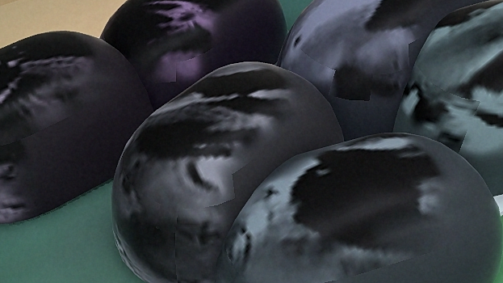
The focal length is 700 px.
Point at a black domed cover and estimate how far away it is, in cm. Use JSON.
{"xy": [167, 187], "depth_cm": 52.2}
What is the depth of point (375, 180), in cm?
51.7
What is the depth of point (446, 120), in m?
0.578
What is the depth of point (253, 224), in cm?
51.3
